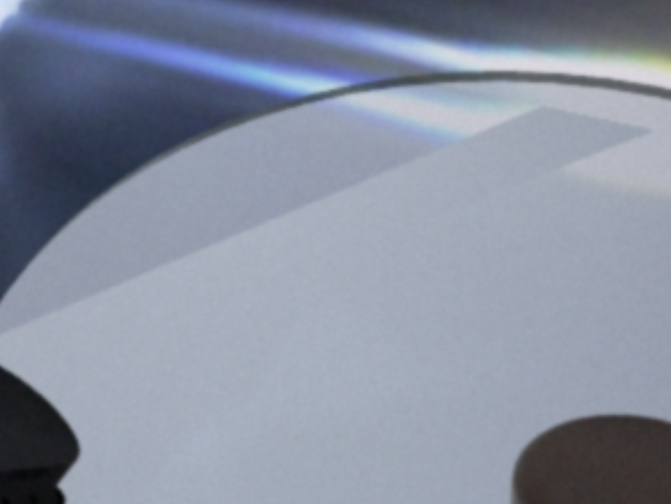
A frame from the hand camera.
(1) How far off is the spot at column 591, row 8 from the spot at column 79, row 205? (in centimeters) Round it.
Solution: 4 centimeters.
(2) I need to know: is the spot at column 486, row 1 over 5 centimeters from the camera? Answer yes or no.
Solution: Yes.
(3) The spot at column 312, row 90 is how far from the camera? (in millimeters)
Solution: 102 millimeters.
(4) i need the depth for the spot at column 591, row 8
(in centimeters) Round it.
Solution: 10 centimeters.
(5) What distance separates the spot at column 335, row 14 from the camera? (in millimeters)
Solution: 100 millimeters.
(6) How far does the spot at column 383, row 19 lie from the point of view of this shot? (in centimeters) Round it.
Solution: 10 centimeters.
